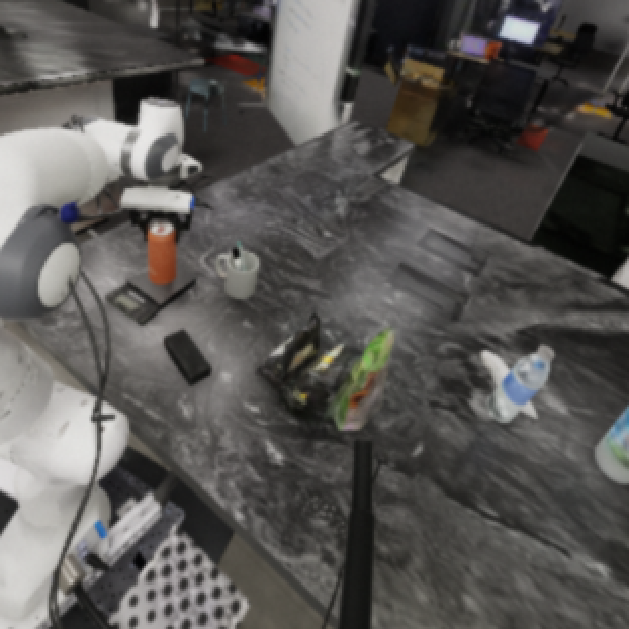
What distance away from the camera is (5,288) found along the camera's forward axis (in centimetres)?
41.9

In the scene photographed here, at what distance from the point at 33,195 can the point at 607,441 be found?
1.13m

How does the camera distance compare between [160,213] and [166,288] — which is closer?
[160,213]

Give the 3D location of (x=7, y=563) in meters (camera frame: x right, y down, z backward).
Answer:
(-0.491, 0.356, -0.841)

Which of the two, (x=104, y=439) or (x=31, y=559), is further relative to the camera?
(x=31, y=559)

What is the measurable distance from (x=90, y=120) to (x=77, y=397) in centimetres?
46.9

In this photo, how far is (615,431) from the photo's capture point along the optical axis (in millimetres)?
980

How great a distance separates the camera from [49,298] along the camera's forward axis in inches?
17.79

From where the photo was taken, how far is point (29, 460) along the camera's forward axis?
2.199ft

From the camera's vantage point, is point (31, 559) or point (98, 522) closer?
point (31, 559)

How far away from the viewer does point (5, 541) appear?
852 millimetres

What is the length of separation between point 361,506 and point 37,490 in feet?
1.70

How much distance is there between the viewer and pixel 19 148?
1.453 ft

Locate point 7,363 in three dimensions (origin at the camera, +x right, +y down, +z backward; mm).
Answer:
(-335, 37, -505)

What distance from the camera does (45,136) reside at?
1.574 feet

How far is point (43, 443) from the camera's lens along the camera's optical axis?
663 mm

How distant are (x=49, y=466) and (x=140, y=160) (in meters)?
0.47

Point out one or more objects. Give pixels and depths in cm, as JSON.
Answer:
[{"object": "black snack bag", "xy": [332, 369], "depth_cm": 87.9}]
